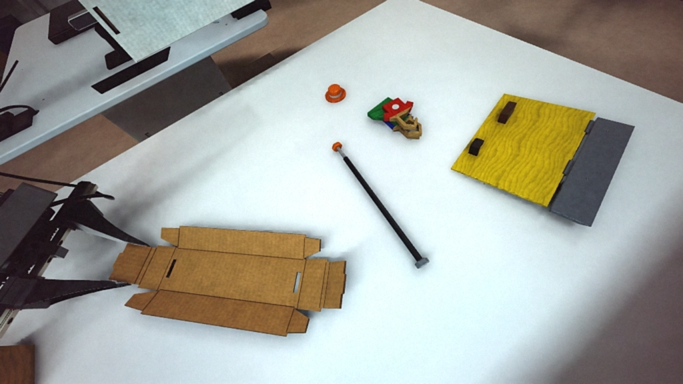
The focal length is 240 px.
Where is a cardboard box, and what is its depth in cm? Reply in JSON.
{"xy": [217, 263], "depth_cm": 29.8}
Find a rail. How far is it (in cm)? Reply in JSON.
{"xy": [423, 263], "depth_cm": 25.0}
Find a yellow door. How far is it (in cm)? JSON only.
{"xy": [533, 157], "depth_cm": 29.0}
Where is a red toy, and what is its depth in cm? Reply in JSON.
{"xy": [395, 113], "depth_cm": 34.6}
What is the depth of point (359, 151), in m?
0.352
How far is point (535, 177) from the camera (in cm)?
27.6
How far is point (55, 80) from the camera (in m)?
0.621
